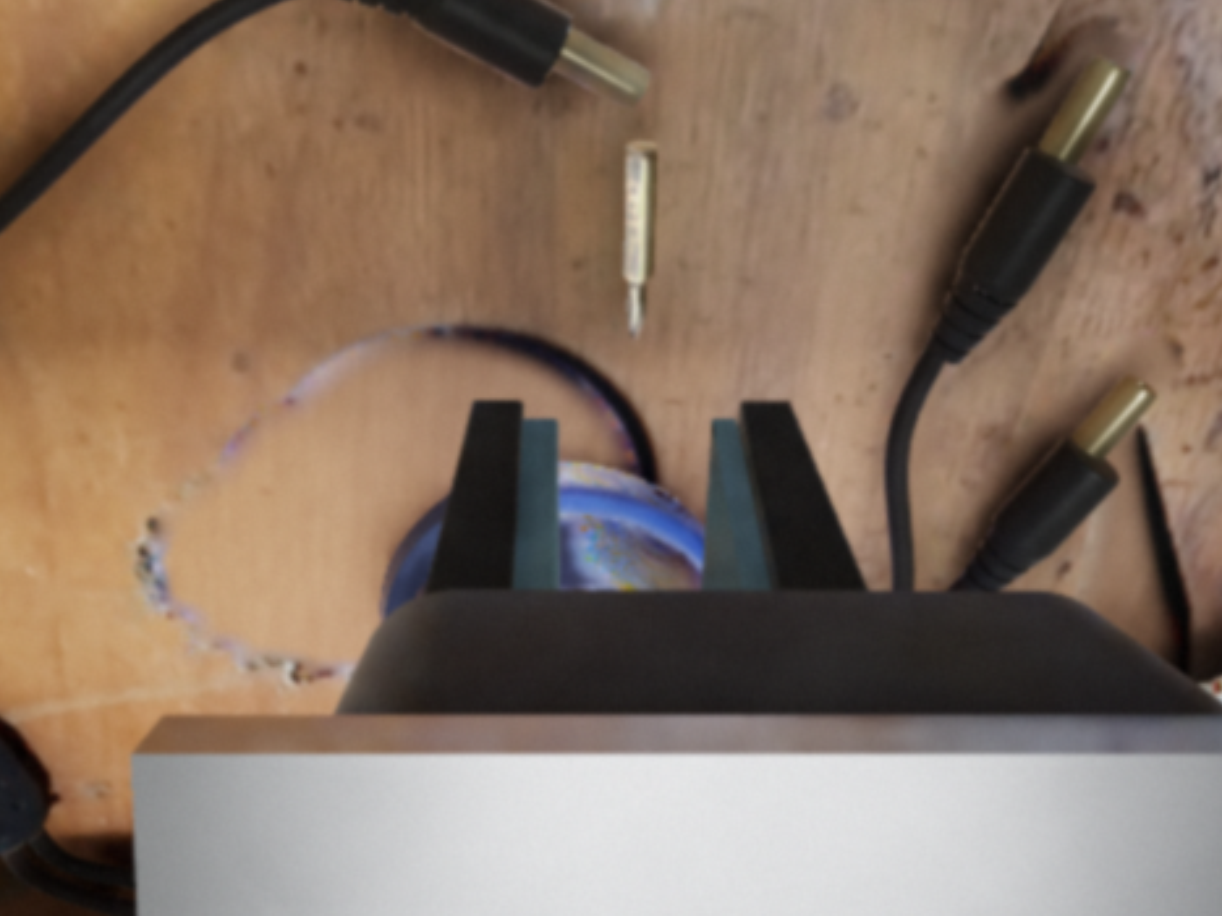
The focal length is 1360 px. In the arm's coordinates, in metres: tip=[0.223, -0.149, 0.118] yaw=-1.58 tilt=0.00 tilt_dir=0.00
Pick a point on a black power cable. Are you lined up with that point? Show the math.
Black power cable: at (1037, 226)
Where the gripper would land: (606, 223)
Error right in the image ≈ 0.055 m
Error up in the image ≈ 0.005 m
Image right, in the arm's axes = (cos(yaw), sin(yaw)) = (cos(-1.58), sin(-1.58)) = (-0.009, -1.000)
Image up, in the arm's axes = (-sin(yaw), cos(yaw)) = (1.000, -0.009)
Move = error right × image right + error up × image up = 0.055 × (-0.009, -1.000) + 0.005 × (1.000, -0.009) = (0.005, -0.055) m
Target = tip + move = (0.223, -0.149) + (0.005, -0.055) = (0.228, -0.204) m
Distance to move = √(0.005² + (-0.055)²) = 0.055 m
Lined up (within 0.02 m)? 0.055 ≥ 0.02, so no
